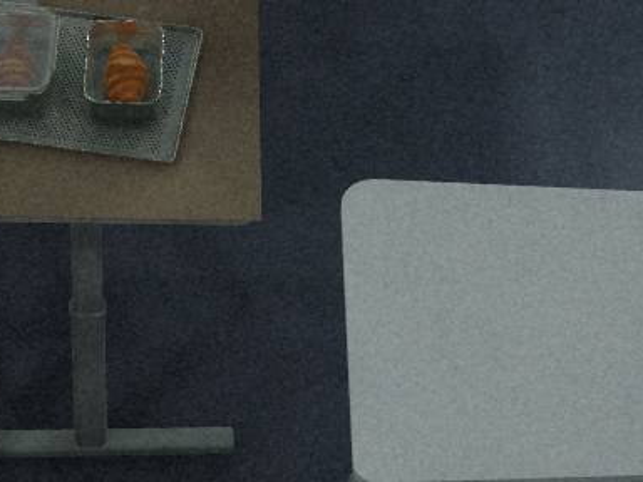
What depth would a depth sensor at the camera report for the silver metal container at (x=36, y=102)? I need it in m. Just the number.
4.33
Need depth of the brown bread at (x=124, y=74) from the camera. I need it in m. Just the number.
4.36
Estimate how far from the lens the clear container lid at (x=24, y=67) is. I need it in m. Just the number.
4.33
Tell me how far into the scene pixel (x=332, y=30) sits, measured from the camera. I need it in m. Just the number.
5.75
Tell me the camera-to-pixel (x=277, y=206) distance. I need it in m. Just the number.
5.43
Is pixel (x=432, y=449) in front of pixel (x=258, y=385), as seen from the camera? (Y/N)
Y
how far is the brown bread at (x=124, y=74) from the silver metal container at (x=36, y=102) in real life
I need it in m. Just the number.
0.15
